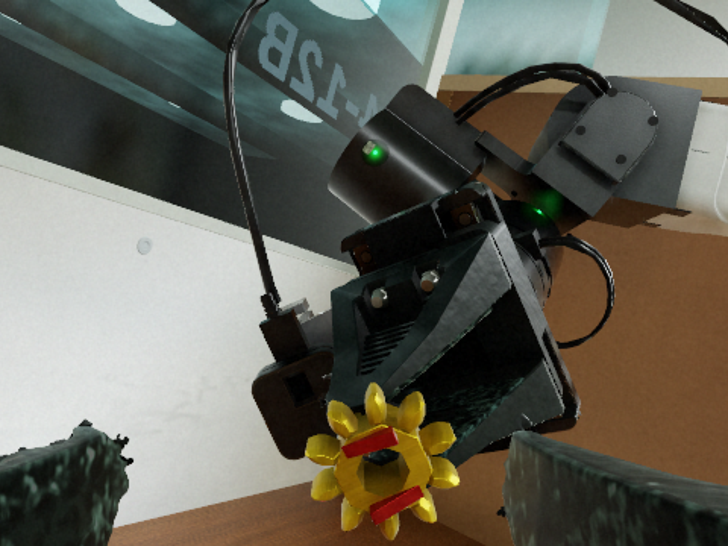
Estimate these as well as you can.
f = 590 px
Q: Can you measure the spot at x=26, y=470 to the spot at x=8, y=152? Report lengths in centimetres.
A: 59.8 cm.
Q: What distance is the yellow gear near x=375, y=484 from the camera at? Report lengths in centimetres.
A: 15.5 cm.
Q: Let me know the depth of the spot at x=26, y=470. Report lengths in centimetres.
A: 6.7 cm.
Q: Is the gap between the camera and the spot at x=625, y=173 smaller than 50 cm?
A: Yes.
Q: Determine whether the spot at x=355, y=331 is located at a distance greater than 40 cm from the camera.
A: No.
Q: How far would I have to move to get from the spot at x=355, y=331 to the yellow gear near x=375, y=484 in a straight line? Report lengths in centimetres.
A: 5.9 cm.
Q: what depth is the spot at x=35, y=514 at
Report lengths in centimetres.
A: 6.9 cm.
Q: Guess how far the spot at x=461, y=299 is from the lens. Report lengths in centimetres.
A: 18.8 cm.
